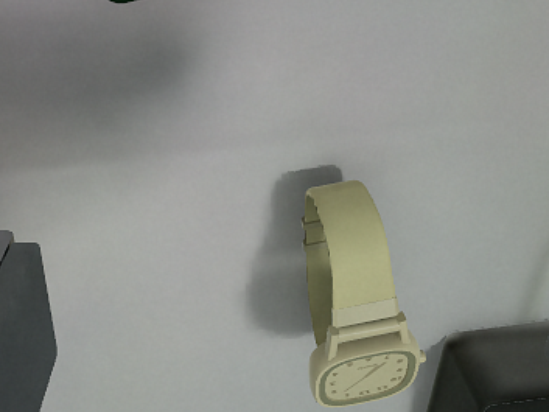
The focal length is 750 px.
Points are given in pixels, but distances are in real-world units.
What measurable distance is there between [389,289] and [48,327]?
13.8 centimetres

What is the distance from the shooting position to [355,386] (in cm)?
23.2

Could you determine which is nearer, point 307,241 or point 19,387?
point 19,387

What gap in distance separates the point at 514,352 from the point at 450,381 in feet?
0.09

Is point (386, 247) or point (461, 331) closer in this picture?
point (386, 247)

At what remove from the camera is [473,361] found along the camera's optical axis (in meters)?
0.29

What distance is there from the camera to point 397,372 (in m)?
0.23

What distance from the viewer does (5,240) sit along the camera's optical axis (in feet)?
0.28

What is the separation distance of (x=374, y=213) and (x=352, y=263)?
1.6 centimetres

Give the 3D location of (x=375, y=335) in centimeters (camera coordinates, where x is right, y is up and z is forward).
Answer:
(2.9, -3.7, 21.4)

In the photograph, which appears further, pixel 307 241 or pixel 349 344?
pixel 307 241

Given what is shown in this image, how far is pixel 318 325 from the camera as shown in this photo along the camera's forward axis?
271 millimetres

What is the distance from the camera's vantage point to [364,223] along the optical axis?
0.21m

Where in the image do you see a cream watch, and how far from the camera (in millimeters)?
(355, 286), 212 millimeters

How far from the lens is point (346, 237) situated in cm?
21.0

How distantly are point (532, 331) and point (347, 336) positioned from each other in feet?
0.40

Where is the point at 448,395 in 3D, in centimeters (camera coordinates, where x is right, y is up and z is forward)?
(7.0, -7.7, 30.2)

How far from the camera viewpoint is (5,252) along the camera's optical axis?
83 mm
